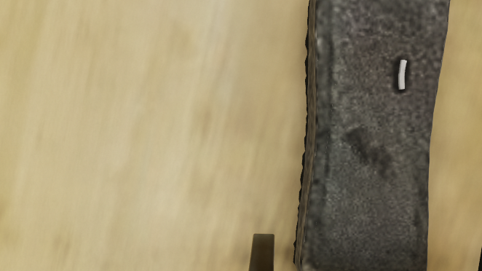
With respect to the gripper tips, the lateral displacement of the dark grey eraser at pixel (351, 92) is 7 mm left.
Lining up the fingers on the spot at pixel (154, 49) means moving them 87 mm left and 70 mm up.
In the wrist camera image, the vertical offset of the dark grey eraser from the gripper's pointing line is 55 mm up.
